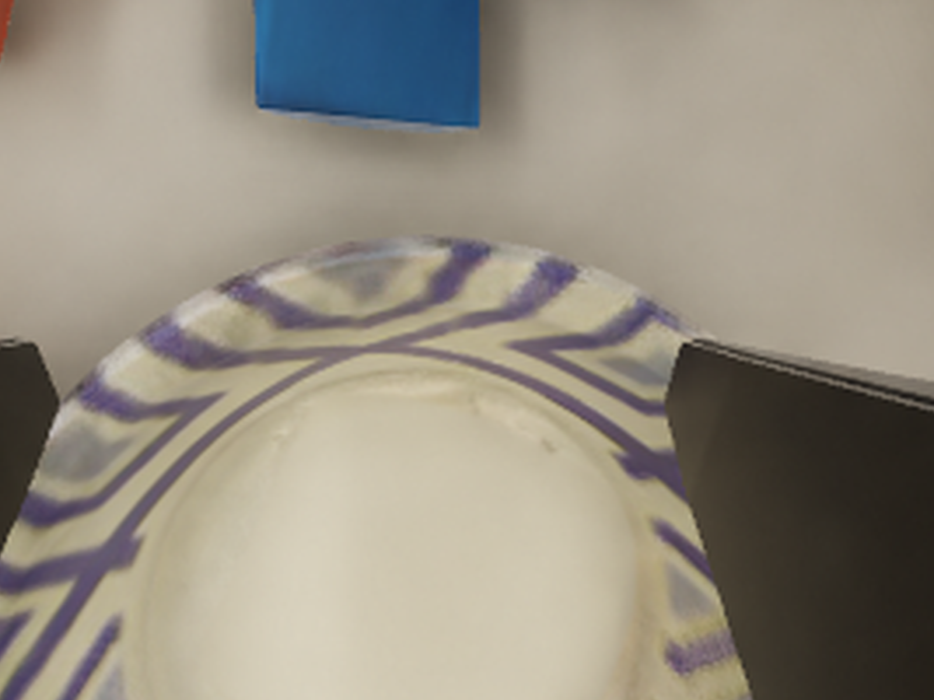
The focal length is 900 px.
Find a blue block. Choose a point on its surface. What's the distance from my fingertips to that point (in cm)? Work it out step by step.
Where the fingertips would meet: pixel (360, 368), depth: about 10.7 cm
Blue block: pixel (337, 19), depth: about 14.9 cm
Forward = object depth - fingertip depth = 14.9 - 10.7 = 4.2 cm
Right of the fingertips: about -0.7 cm
Down from the fingertips: about -5.3 cm
Distance = sqrt(forward^2 + right^2 + down^2) = sqrt(4.2^2 + (-0.7)^2 + (-5.3)^2) = 6.8 cm
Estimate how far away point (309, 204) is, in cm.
16.9
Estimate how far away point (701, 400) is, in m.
0.10
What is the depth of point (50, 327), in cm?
16.7
